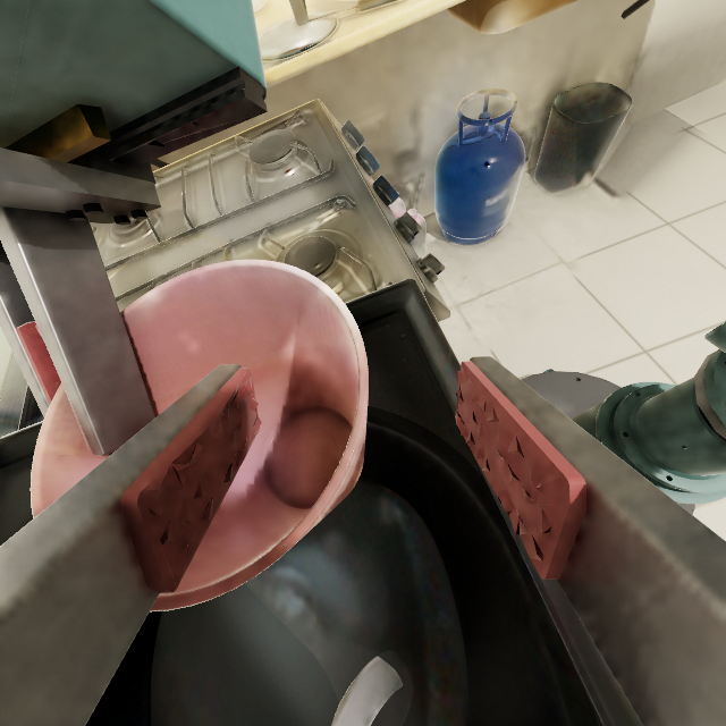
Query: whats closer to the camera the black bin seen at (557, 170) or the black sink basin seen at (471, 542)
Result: the black sink basin
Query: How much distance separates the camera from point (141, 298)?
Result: roughly 105 mm
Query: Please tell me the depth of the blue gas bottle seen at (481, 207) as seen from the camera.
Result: roughly 1216 mm
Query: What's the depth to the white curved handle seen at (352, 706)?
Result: roughly 306 mm
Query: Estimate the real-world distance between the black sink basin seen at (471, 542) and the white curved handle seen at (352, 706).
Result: roughly 210 mm
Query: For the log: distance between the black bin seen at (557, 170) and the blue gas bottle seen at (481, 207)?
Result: roughly 506 mm
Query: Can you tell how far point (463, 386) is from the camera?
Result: roughly 71 mm
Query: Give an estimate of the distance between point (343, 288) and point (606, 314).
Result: roughly 1243 mm
